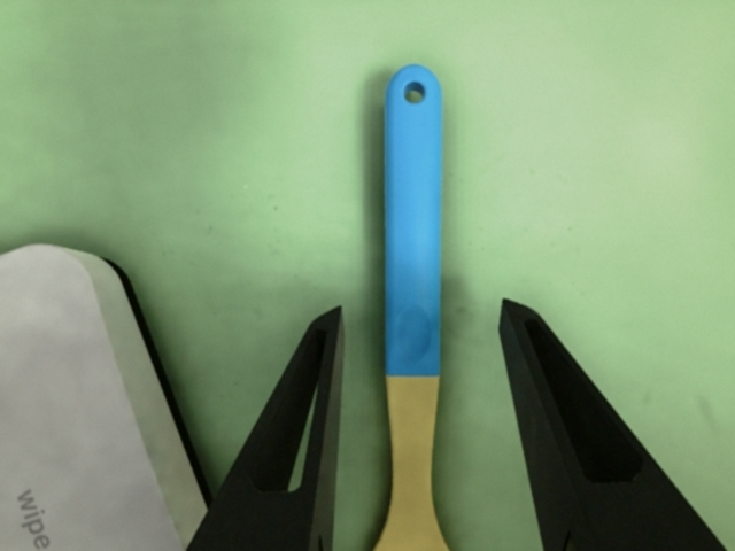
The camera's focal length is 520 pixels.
The camera is separated from point (542,227) by 14.2 cm.
The camera is separated from the spoon at (420,156) by 12.3 cm.
The camera is separated from point (401,155) by 12.4 cm.
The camera is separated from point (68,150) by 14.7 cm.
The camera is separated from point (361,9) by 14.1 cm.
The camera is separated from point (691,343) by 14.1 cm.
The distance between the camera and point (47,9) comes out to 14.6 cm.
From where the picture was taken, point (379,317) is about 14.5 cm away.
